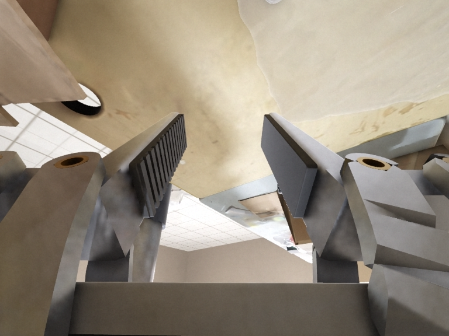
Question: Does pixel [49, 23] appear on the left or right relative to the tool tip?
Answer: Left, judging by the image.

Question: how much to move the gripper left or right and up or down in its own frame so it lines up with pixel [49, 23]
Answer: It's 18.8 centimeters to the left and 7.5 centimeters up.

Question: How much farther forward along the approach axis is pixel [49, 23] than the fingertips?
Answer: Pixel [49, 23]: 13.6 centimeters.

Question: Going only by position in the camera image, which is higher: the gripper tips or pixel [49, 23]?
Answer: In the camera image, pixel [49, 23] appears higher than the gripper tips.

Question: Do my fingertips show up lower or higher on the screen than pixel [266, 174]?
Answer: In the frame, the fingertips appear higher than pixel [266, 174].

